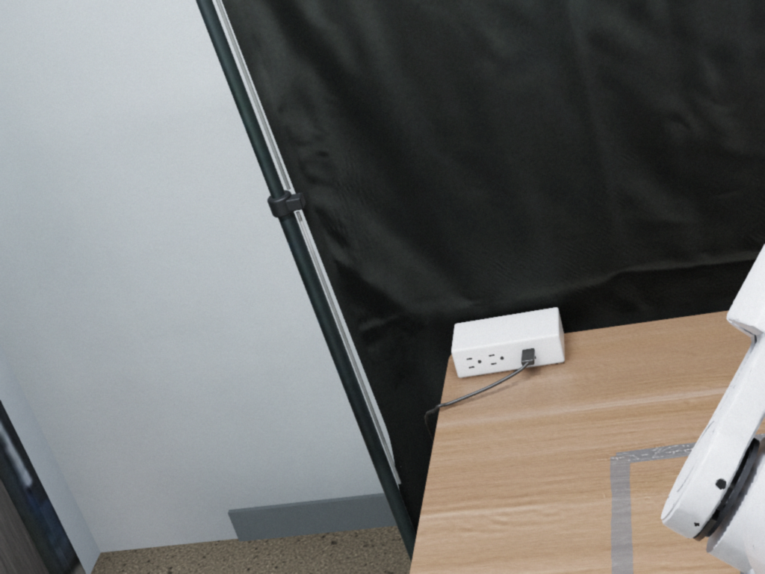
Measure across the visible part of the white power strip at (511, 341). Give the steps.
True span ≈ 14.4 cm
Endpoints: (451, 351), (563, 334)
Apparent span = sqrt((563 - 451)^2 + (351 - 334)^2) = 113 px
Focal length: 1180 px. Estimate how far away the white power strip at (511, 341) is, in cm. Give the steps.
Distance = focal length * true span / apparent span = 1180 * 14.4 / 113 = 150.4 cm
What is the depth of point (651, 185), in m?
1.42
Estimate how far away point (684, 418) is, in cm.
133.1
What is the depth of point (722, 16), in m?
1.31
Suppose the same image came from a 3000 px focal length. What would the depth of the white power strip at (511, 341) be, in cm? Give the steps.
Distance = focal length * true span / apparent span = 3000 * 14.4 / 113 = 382.3 cm
